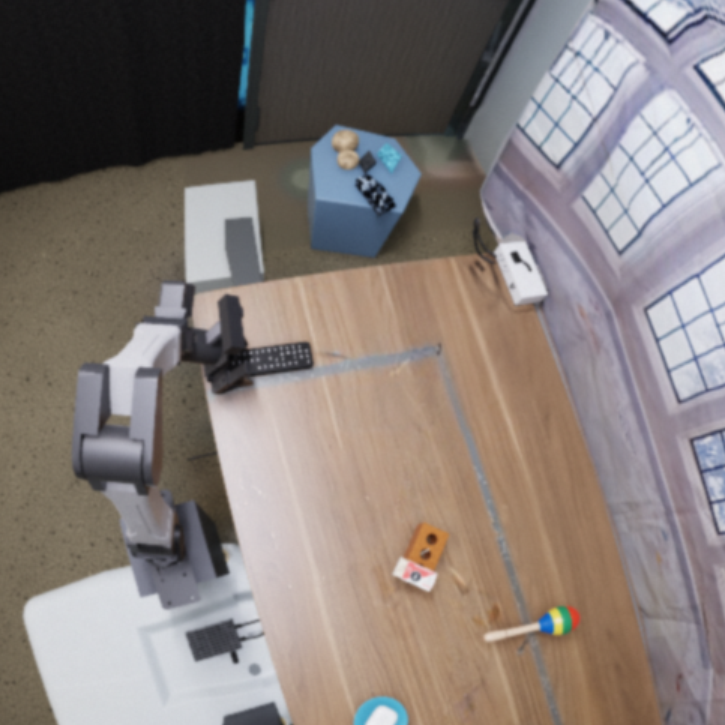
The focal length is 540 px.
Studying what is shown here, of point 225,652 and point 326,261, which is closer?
point 225,652

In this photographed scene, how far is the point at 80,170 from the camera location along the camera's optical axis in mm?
1993

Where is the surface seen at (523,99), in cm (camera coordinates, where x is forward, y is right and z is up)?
(204.9, 67.3, 113.4)

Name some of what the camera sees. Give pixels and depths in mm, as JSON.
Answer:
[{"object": "white box", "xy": [515, 254], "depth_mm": 1150}, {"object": "blue round disc", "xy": [362, 715], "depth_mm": 782}, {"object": "blue hexagonal block", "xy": [367, 234], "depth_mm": 1977}]

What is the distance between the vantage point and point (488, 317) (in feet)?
3.710

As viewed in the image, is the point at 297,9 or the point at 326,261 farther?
the point at 326,261

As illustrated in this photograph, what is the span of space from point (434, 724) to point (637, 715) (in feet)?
1.539

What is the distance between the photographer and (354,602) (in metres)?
0.865

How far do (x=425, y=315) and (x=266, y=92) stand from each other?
1.426 meters

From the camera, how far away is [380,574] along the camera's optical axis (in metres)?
0.892

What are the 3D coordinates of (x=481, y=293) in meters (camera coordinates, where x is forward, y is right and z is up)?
(1.150, 0.258, 0.152)

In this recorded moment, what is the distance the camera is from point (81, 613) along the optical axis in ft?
3.798

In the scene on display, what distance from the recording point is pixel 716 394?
0.705 metres

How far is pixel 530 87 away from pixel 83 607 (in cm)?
241.9

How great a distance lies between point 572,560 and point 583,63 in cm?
97.0

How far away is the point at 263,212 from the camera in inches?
83.95

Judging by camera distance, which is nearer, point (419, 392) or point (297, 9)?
point (419, 392)

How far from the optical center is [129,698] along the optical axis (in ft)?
3.611
